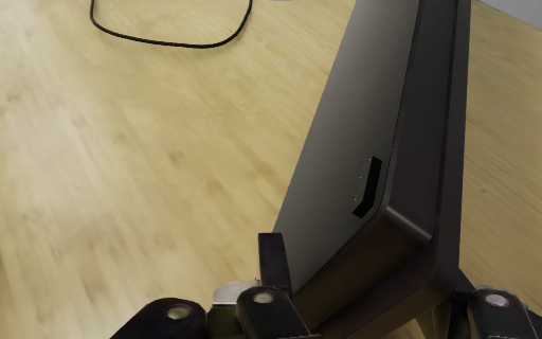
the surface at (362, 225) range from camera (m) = 0.144
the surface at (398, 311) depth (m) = 0.135
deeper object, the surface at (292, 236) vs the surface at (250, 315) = surface at (292, 236)
